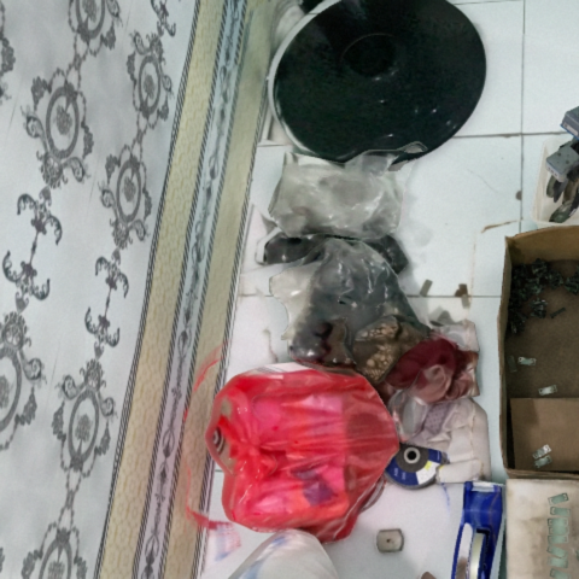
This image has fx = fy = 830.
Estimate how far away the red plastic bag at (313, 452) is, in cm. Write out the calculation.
Real size ≈ 28.8 cm
Edges: (205, 431), (385, 467)
Size in the image = √((385 - 205)² + (467 - 431)²) = 184 px
Distance from the camera = focal length · real size / size in the image = 830 · 28.8 / 184 = 129.9 cm
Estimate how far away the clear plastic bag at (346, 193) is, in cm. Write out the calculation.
Real size ≈ 24.6 cm
Edges: (271, 199), (405, 189)
Size in the image = √((405 - 271)² + (199 - 189)²) = 134 px
Distance from the camera = focal length · real size / size in the image = 830 · 24.6 / 134 = 152.4 cm
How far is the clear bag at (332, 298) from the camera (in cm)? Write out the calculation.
Real size ≈ 20.5 cm
Edges: (284, 307), (400, 286)
Size in the image = √((400 - 284)² + (307 - 286)²) = 118 px
Distance from the camera = focal length · real size / size in the image = 830 · 20.5 / 118 = 144.2 cm
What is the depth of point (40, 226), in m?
0.97
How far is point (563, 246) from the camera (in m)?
1.40
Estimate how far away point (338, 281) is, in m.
1.44
